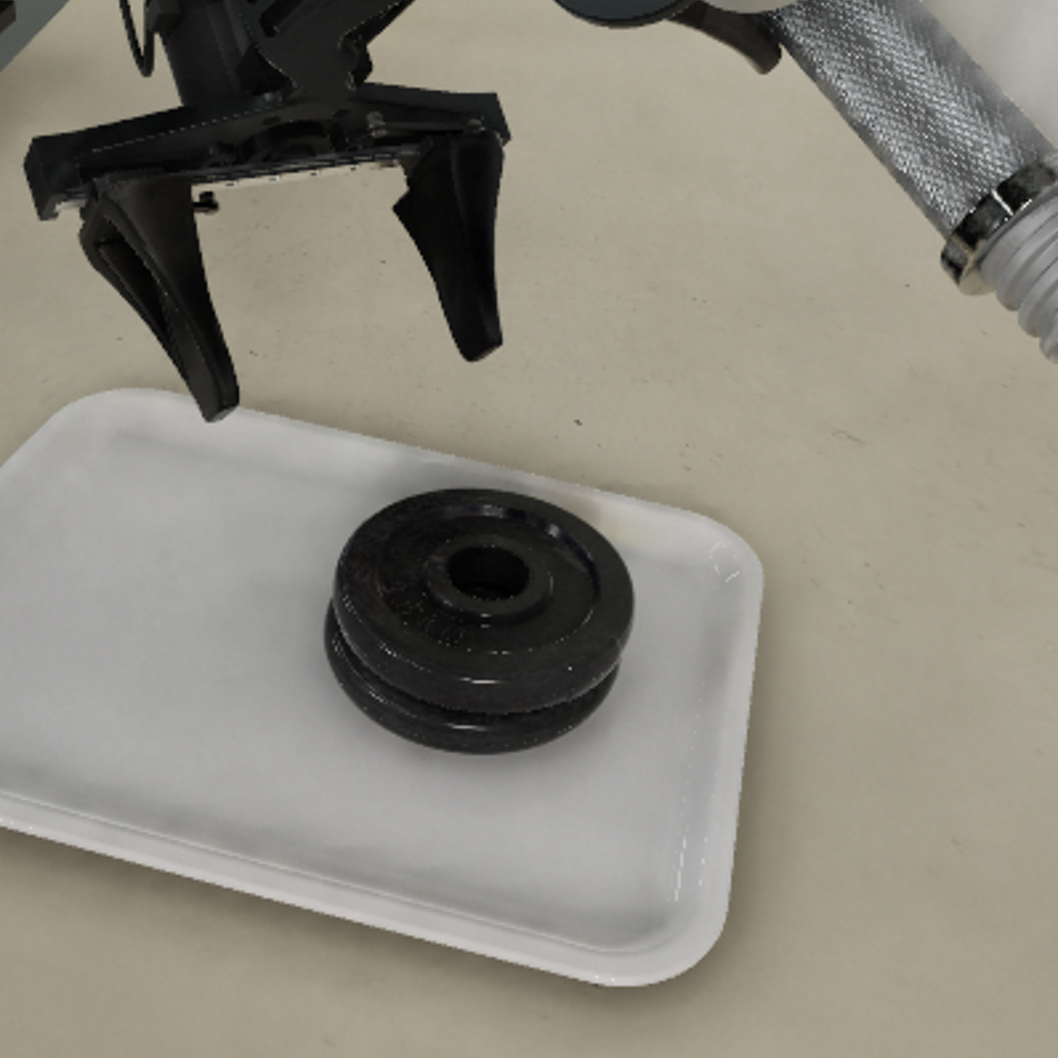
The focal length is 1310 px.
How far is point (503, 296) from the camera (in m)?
0.635
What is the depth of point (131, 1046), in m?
0.303
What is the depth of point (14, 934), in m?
0.322
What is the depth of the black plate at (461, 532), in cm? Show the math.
Actual size ≈ 9.2 cm
Opposite edges: (332, 599), (634, 599)
Size in the image = 634 - 332 = 302 px
Distance = focal length * actual size / size in the image = 1310 * 9.2 / 302 = 39.9 cm
